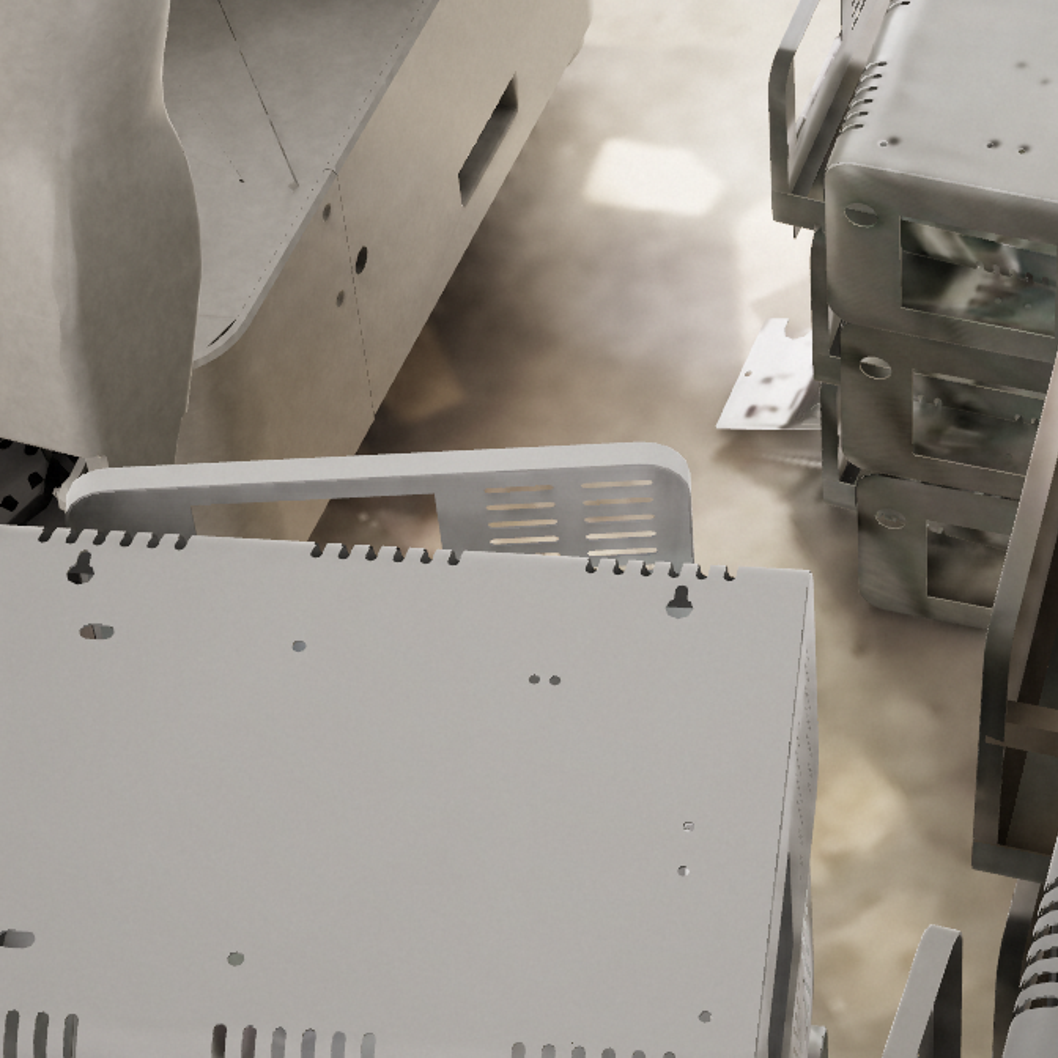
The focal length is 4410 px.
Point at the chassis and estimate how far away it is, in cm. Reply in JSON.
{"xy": [117, 496], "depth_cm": 134.1}
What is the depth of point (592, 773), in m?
1.254
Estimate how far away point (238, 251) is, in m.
2.109
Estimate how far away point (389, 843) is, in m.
1.240
